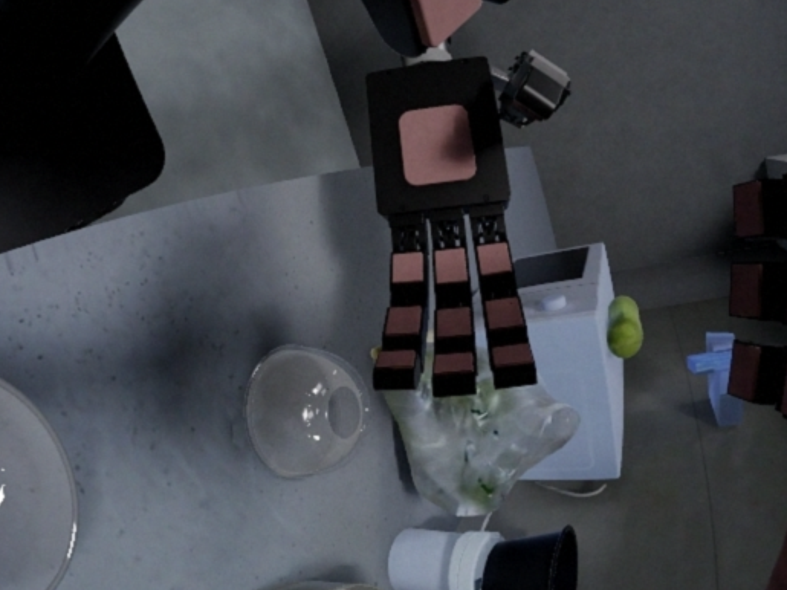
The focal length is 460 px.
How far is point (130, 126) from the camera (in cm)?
70.0
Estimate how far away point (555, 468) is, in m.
0.682
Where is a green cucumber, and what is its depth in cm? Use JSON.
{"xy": [619, 333], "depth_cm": 60.5}
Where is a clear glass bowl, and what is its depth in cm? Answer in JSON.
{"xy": [301, 430], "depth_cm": 36.0}
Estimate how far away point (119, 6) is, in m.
0.344
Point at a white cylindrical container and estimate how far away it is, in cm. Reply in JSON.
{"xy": [417, 578], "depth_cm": 48.8}
